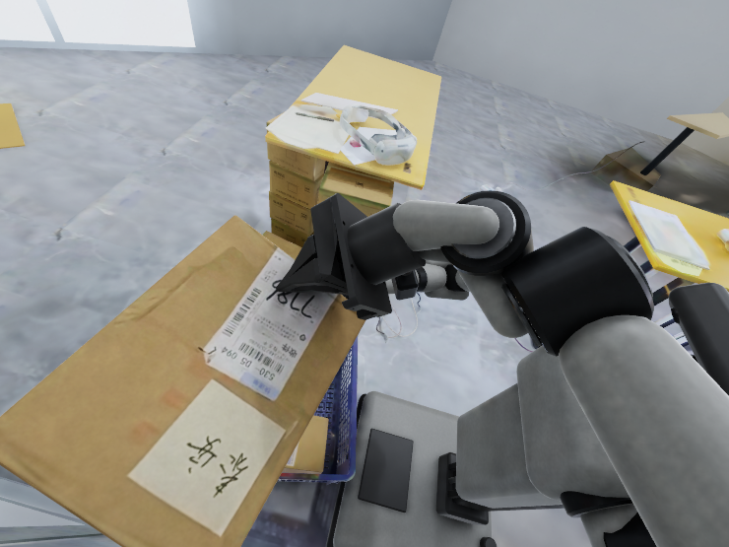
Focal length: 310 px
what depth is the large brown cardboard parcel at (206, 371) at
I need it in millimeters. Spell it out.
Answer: Two hundred sixty-four millimetres.
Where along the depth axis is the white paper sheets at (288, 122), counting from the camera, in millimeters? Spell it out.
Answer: One thousand ninety-five millimetres.
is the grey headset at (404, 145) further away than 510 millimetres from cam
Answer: Yes.
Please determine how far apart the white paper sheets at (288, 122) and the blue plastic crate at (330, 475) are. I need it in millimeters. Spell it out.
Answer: One thousand one hundred thirty-three millimetres.
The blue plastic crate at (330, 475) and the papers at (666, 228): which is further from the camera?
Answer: The papers.
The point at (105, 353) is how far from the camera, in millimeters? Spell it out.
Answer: Two hundred forty-five millimetres.
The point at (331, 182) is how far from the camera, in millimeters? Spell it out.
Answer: One thousand thirty-five millimetres.
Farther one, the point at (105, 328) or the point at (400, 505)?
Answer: The point at (400, 505).
